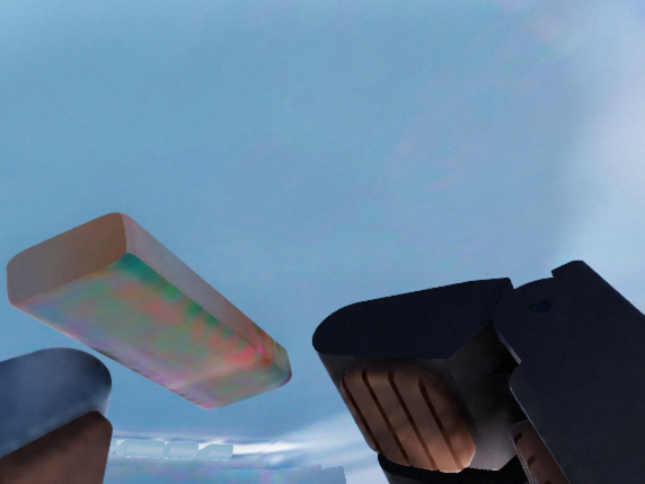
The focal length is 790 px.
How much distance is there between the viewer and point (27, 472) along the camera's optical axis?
0.089 meters

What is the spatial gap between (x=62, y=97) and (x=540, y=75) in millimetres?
51

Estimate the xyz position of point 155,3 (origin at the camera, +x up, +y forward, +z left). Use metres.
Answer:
(0.020, 0.068, 0.015)

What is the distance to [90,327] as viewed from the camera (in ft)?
0.326

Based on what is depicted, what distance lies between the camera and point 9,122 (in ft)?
0.246

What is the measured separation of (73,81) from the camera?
7.3 centimetres

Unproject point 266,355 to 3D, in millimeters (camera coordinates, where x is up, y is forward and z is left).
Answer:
(-18, 123, 9)

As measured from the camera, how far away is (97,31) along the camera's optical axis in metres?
0.069

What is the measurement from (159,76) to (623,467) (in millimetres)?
55

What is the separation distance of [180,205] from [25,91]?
26 mm

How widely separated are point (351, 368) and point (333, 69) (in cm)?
4.0

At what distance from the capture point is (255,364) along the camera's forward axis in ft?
0.403

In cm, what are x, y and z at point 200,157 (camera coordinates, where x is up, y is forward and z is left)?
(0.9, 8.7, 1.4)

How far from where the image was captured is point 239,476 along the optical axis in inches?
7.44

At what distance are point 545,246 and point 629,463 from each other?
0.198 ft

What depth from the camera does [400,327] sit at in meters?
0.104

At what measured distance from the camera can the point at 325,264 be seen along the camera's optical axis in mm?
115
